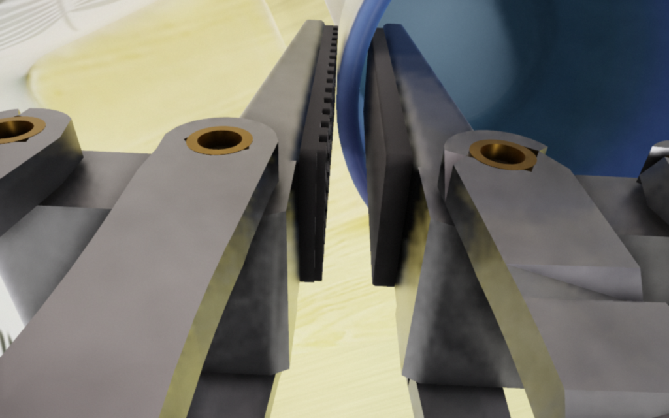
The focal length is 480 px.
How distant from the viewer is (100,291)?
0.088 feet

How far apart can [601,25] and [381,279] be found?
11.5 centimetres

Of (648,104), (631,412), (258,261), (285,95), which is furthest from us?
(648,104)

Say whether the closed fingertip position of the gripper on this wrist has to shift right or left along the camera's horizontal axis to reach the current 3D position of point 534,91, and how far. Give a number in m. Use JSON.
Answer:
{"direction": "right", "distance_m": 0.069}

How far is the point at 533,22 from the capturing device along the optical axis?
0.17 meters

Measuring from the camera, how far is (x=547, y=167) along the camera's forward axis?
42 mm

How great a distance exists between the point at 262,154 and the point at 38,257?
0.079 feet

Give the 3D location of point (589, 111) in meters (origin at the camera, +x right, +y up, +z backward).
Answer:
(0.074, 0.028, -0.138)

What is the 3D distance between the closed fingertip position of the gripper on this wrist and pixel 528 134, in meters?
0.08

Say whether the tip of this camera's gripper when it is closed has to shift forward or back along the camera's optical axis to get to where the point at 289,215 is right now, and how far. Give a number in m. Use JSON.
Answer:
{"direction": "back", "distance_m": 0.064}

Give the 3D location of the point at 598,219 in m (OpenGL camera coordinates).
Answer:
(0.019, -0.001, -0.035)

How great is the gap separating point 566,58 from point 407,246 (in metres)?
0.13

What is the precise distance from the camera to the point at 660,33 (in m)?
0.11

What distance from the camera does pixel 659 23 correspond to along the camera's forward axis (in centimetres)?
10.8

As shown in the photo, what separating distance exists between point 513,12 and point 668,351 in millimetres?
167

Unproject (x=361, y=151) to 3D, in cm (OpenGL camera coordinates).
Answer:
(0.6, 1.2, -9.7)

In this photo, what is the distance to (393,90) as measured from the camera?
2.84 inches

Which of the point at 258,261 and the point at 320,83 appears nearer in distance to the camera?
the point at 258,261

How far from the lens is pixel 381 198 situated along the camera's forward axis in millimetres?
57

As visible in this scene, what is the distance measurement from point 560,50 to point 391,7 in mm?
60

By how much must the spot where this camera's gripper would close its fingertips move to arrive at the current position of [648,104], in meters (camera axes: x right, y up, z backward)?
(0.072, -0.006, -0.005)

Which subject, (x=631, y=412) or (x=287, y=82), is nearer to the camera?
(x=631, y=412)

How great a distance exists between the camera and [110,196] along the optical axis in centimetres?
4.3

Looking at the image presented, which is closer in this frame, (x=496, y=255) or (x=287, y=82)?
(x=496, y=255)

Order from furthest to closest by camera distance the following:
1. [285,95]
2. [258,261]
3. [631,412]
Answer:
[285,95], [258,261], [631,412]

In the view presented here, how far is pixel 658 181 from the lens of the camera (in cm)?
4.4
